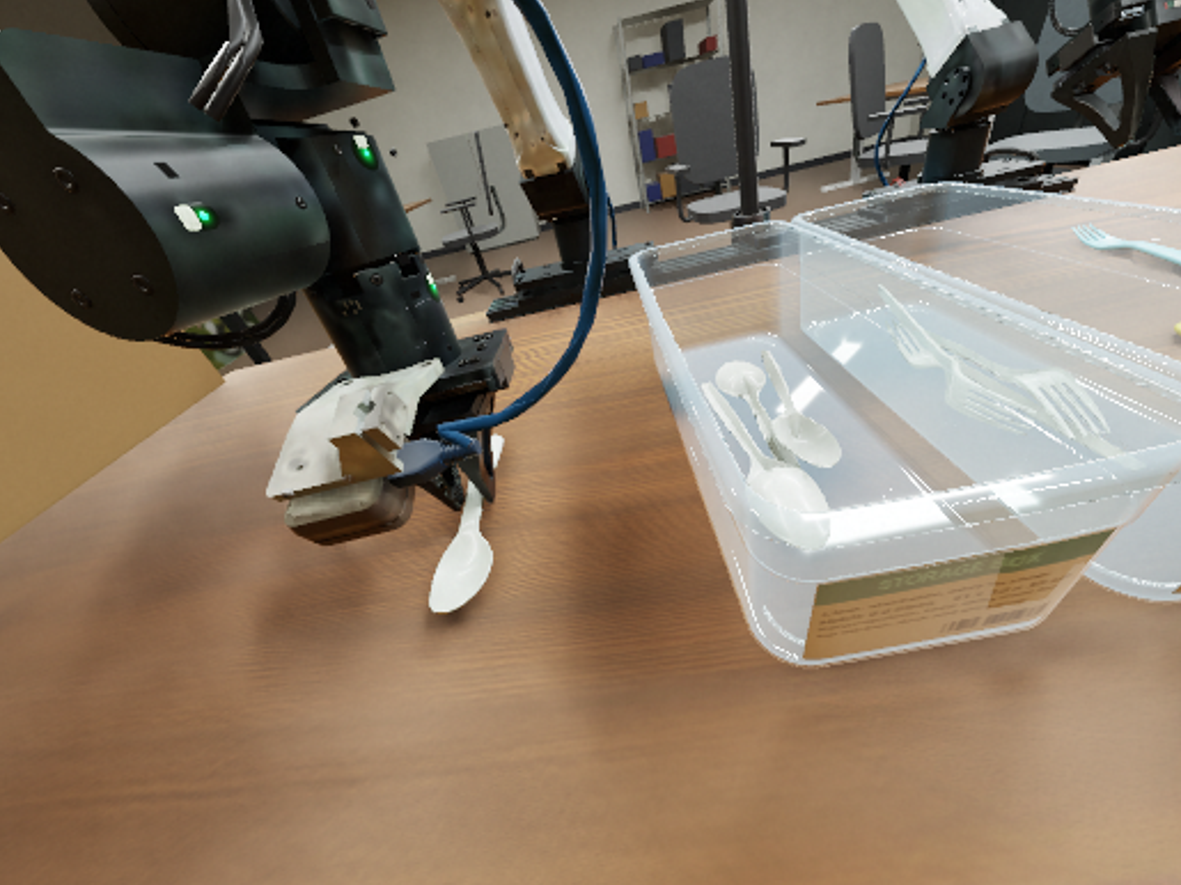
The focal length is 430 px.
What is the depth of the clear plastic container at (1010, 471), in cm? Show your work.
Real size ≈ 15.5 cm
Edges: (921, 275), (1005, 632)
Apparent size = √((1005 − 921)² + (632 − 275)²) = 367 px
Distance = focal length × real size / apparent size = 430 × 15.5 / 367 = 18.2 cm
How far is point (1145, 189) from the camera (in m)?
0.514
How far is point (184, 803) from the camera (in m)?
0.176
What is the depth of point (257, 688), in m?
0.212
